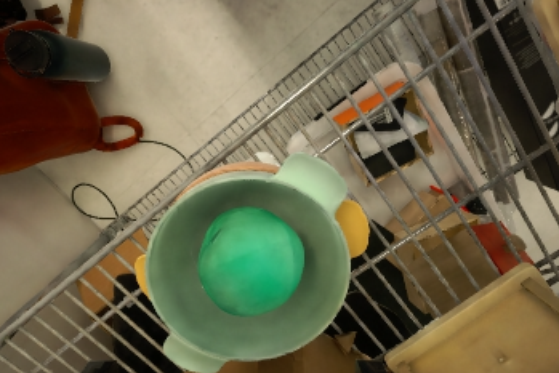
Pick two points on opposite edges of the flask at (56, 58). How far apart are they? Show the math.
Physical span ≈ 8.8 cm
Endpoints: (55, 79), (58, 33)
Span in the image = √((58 − 55)² + (79 − 33)²) = 46 px
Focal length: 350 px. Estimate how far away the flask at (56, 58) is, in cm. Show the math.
Distance = focal length × physical span / span in the image = 350 × 8.8 / 46 = 67.0 cm
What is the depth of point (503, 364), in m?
0.255
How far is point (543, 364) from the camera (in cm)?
23.7
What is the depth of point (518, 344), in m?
0.258
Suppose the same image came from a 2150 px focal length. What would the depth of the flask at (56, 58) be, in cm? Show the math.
Distance = focal length × physical span / span in the image = 2150 × 8.8 / 46 = 411.3 cm
